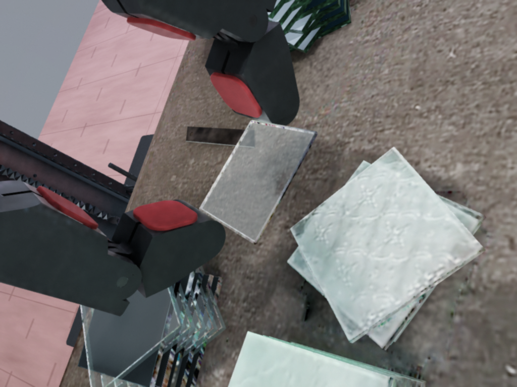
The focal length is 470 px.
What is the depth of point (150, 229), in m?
0.249
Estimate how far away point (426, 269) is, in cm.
26.1
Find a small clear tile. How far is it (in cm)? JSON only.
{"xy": [244, 193], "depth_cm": 25.3}
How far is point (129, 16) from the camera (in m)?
0.228
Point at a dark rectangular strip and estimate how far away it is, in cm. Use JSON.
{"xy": [225, 139], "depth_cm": 44.2}
